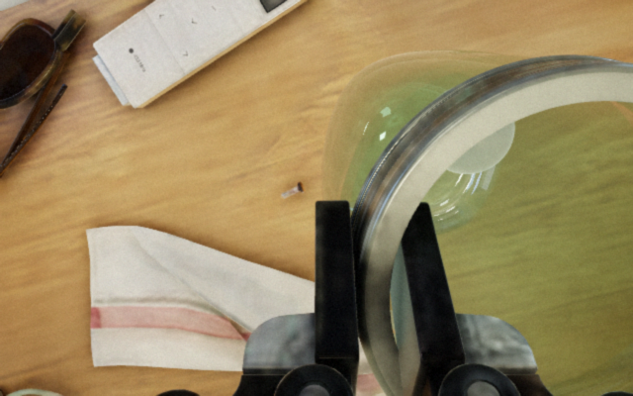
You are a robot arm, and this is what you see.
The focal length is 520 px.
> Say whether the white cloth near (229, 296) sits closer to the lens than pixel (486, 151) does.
No.
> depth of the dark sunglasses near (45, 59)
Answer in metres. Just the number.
0.298
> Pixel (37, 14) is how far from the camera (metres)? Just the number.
0.308
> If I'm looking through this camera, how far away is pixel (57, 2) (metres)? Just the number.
0.306
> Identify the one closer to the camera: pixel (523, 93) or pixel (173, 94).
pixel (523, 93)
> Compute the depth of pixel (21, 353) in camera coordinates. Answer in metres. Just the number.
0.358
